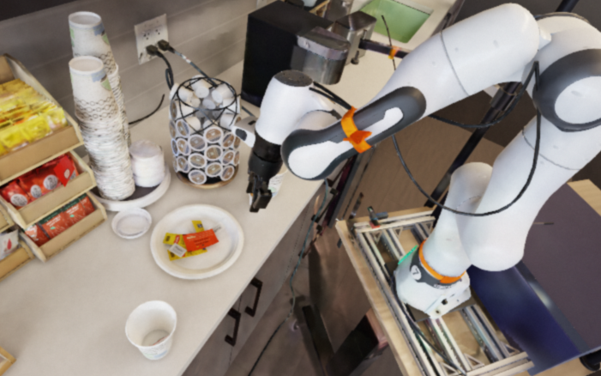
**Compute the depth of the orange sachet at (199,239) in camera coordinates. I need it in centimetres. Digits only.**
92.9

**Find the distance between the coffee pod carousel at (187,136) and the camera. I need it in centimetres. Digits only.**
91.2

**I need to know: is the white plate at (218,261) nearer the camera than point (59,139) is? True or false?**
false

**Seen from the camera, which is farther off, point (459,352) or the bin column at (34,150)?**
point (459,352)

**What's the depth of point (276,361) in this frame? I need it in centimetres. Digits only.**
160.3

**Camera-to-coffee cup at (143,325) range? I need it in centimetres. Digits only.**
73.2

